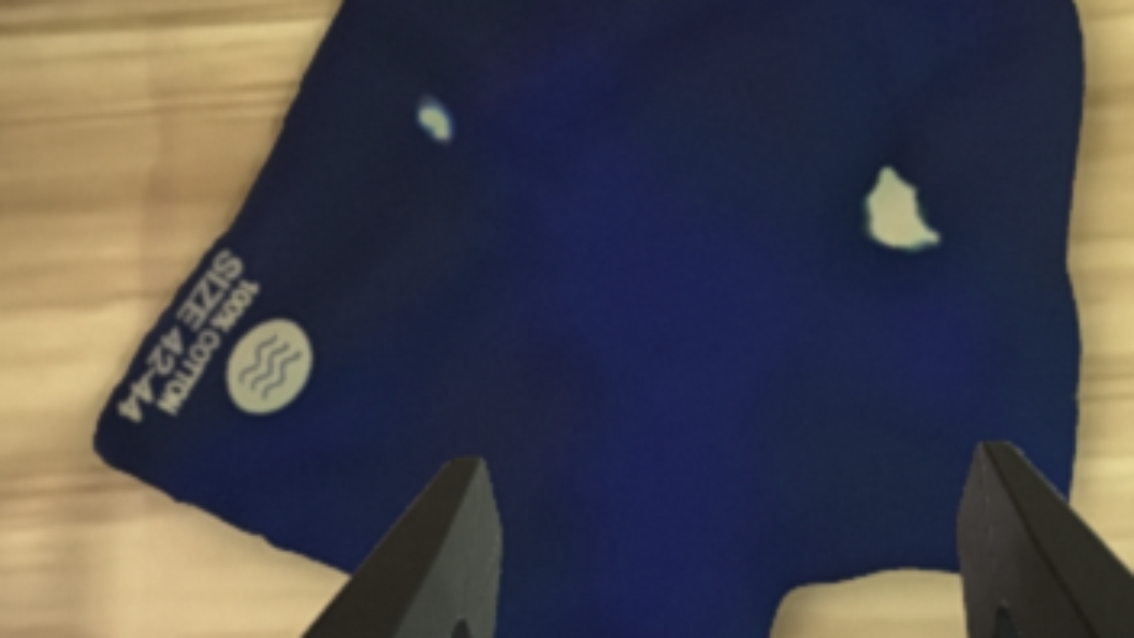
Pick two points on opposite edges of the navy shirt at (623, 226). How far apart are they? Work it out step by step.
Physical size ~ 27.4 cm
Opposite edges: (309, 63), (1075, 461)
Size in pixels = sqrt((1075 - 309)**2 + (461 - 63)**2) = 863 px
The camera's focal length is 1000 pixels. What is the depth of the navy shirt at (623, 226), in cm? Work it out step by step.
Distance from the camera = focal length * physical size / size in pixels = 1000 * 27.4 / 863 = 31.7 cm
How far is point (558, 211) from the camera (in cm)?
31.6
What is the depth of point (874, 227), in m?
0.313
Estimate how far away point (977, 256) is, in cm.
31.0
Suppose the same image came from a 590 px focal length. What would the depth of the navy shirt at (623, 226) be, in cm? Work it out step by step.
Distance from the camera = focal length * physical size / size in pixels = 590 * 27.4 / 863 = 18.7 cm
